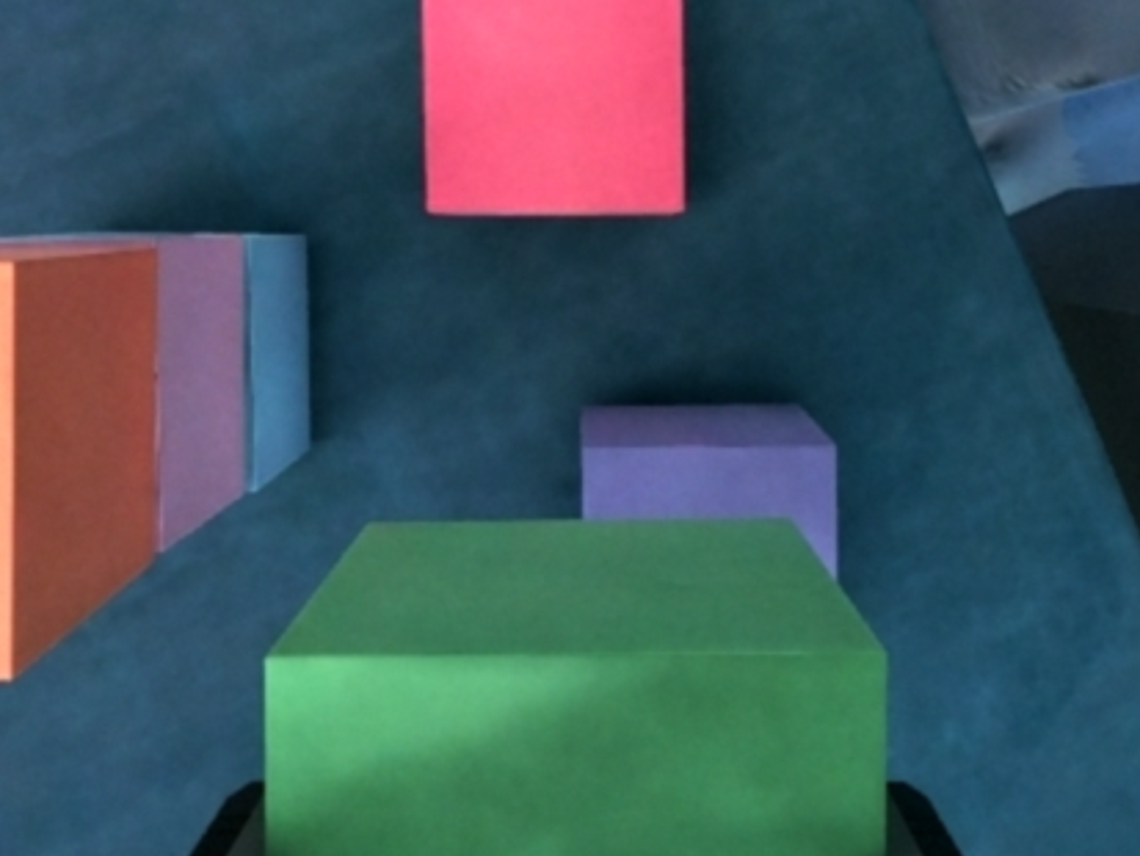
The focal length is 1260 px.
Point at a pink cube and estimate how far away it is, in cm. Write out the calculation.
Position in the image: (534, 73)
Edge pixels: (425, 82), (681, 82)
Apparent size = 681 - 425 = 256 px
Actual size ≈ 6.9 cm
Distance = focal length × actual size / apparent size = 1260 × 6.9 / 256 = 34.0 cm
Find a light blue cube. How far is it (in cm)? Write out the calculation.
Position in the image: (285, 271)
Edge pixels: (276, 234), (276, 477)
Apparent size = 477 - 234 = 243 px
Actual size ≈ 7.1 cm
Distance = focal length × actual size / apparent size = 1260 × 7.1 / 243 = 36.8 cm
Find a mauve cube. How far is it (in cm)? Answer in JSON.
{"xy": [205, 479], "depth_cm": 31.1}
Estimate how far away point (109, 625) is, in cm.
41.5
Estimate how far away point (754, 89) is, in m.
0.411
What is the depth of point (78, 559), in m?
0.236
